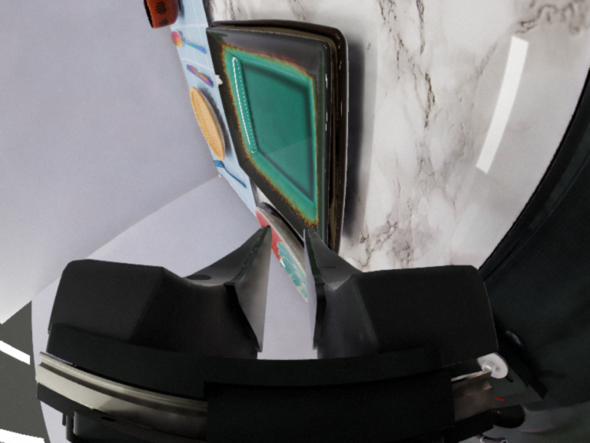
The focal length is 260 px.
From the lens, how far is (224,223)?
0.73 meters

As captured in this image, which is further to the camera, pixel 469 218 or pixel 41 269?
pixel 41 269

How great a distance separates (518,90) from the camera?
2.69 inches

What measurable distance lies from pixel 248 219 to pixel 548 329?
27.69 inches

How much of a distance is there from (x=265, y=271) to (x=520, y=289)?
14.3 cm

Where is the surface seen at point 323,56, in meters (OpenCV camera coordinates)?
(0.014, -0.085, 0.117)

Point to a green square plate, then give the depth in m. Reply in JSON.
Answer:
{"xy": [264, 113], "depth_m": 0.255}

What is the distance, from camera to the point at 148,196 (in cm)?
75.3

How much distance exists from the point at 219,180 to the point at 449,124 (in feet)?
2.70

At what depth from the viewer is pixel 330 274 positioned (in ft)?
0.26

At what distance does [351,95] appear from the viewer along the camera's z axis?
160 millimetres

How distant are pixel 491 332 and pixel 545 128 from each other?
9.7 cm

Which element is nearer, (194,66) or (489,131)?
(489,131)

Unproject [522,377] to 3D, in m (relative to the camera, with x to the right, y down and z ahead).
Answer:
(0.146, 0.100, 0.101)

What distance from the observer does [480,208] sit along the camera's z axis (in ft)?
0.38

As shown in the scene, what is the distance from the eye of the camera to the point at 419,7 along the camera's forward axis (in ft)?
0.27

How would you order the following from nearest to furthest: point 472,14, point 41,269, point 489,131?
point 472,14 < point 489,131 < point 41,269

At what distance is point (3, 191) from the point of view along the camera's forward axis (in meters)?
0.40
